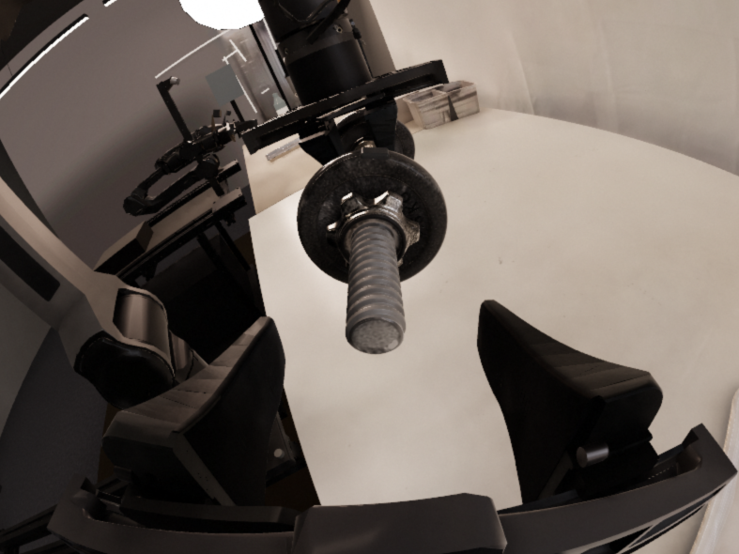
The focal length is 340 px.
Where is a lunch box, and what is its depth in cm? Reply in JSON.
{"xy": [444, 107], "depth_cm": 85.9}
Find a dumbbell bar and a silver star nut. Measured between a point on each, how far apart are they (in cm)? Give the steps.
Dumbbell bar: at (376, 305), depth ≈ 13.1 cm
Silver star nut: at (407, 235), depth ≈ 19.3 cm
Gap across the image ≈ 3.8 cm
Depth gap = 19.3 − 13.1 = 6.2 cm
Straight-line distance = √(gap across the image² + depth gap²) = √(3.8² + 6.2²) = 7.3 cm
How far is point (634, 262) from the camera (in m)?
0.316
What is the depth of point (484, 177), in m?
0.575
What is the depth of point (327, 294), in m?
0.474
